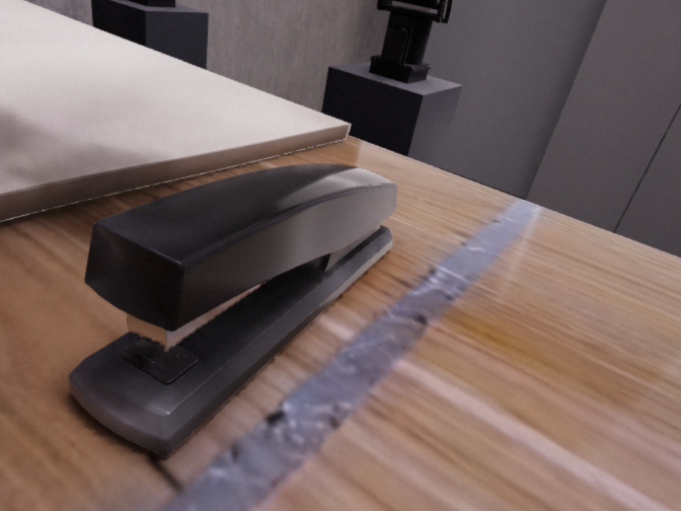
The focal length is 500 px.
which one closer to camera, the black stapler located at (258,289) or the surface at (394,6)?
the black stapler located at (258,289)

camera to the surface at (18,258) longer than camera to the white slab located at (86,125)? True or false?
false

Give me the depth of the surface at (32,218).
22.1 centimetres

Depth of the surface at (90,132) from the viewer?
28.0 centimetres

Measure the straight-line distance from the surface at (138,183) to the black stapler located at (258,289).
11.6 centimetres

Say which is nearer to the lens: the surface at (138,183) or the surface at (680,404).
the surface at (680,404)

